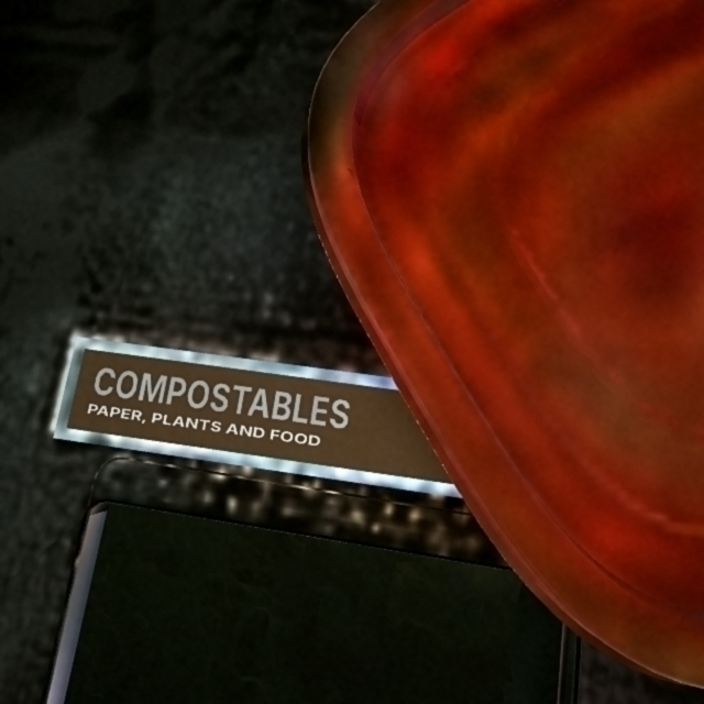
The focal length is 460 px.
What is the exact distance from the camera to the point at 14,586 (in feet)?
0.444

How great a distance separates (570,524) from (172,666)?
20.44 inches

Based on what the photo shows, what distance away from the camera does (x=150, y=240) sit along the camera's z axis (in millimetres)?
152

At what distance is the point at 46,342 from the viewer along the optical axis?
0.147 meters

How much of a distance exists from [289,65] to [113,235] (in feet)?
0.278

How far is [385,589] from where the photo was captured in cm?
48.8

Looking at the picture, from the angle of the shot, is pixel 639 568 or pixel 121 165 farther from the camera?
pixel 121 165

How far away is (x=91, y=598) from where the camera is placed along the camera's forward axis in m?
0.507

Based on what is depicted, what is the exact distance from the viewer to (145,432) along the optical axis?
0.461 feet

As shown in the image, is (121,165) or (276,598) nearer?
(121,165)

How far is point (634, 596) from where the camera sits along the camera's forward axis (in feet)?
0.253

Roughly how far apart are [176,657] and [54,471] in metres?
0.428

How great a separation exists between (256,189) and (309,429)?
0.081 m

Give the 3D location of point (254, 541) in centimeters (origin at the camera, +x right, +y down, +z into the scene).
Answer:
(-10.1, 19.6, 47.3)

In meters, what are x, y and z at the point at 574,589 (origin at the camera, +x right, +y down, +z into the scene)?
(0.038, 0.040, 0.077)

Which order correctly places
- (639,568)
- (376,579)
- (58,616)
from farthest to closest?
(376,579) > (58,616) > (639,568)

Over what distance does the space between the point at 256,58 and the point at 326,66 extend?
8.3cm

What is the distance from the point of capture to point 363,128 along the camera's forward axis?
0.324 feet

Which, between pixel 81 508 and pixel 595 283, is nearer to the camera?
pixel 595 283

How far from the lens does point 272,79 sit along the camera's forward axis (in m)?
0.159

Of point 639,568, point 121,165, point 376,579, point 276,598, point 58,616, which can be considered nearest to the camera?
point 639,568

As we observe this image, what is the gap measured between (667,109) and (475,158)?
0.042 meters

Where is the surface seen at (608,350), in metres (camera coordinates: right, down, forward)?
(0.050, 0.000, 0.089)
